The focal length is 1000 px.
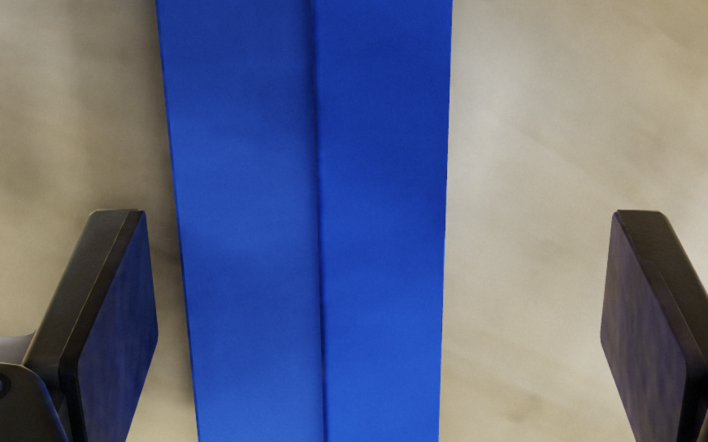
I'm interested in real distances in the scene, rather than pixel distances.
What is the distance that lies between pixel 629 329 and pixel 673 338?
20mm

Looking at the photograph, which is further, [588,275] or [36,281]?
[588,275]

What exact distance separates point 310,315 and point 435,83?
42mm

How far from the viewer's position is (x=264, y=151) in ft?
0.466

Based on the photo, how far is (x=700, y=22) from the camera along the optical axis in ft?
0.631

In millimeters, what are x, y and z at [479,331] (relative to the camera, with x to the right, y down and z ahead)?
(26, 23, 207)

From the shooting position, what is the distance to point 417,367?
0.161m

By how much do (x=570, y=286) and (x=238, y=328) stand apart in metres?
0.084

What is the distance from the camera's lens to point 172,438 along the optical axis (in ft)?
0.633

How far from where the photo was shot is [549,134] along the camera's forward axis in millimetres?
192

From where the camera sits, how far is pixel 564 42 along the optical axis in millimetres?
184

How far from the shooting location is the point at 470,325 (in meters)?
0.206

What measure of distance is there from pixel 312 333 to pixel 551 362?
3.12 inches

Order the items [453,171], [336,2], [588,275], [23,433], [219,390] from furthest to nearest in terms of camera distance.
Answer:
[588,275] > [453,171] > [219,390] > [336,2] > [23,433]

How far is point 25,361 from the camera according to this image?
10.8 centimetres

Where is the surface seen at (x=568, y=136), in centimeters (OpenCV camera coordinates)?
(4.2, -1.6, 19.4)

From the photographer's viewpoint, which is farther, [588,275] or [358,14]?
[588,275]
